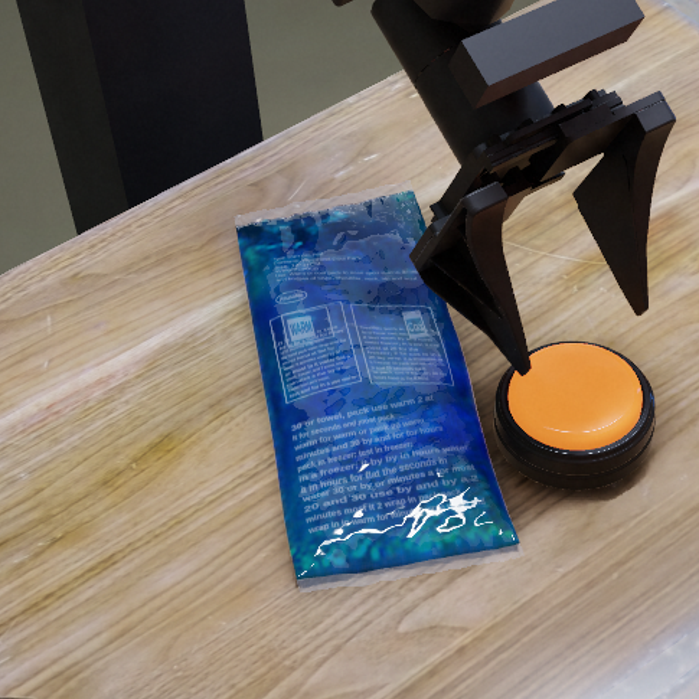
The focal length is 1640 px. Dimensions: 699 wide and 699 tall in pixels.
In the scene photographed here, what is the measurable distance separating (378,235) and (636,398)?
0.216 meters

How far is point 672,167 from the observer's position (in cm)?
106.5

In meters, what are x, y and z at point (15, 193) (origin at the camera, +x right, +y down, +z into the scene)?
(-0.490, -0.228, 2.396)

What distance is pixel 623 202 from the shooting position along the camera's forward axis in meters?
0.855

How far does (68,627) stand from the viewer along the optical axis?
86.0 centimetres

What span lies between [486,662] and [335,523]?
0.367 ft

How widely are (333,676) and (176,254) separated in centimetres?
32.6

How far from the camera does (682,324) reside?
973 mm

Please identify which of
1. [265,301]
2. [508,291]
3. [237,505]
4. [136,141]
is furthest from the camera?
[136,141]

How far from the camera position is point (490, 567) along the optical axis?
86.8cm

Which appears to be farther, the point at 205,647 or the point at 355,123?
the point at 355,123

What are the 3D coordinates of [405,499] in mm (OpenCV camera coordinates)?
(30, 81, 886)

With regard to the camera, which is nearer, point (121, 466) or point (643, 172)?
point (643, 172)

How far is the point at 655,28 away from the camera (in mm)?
1164

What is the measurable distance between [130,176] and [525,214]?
45.1 centimetres

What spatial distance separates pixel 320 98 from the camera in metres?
2.496

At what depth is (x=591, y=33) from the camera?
0.765m
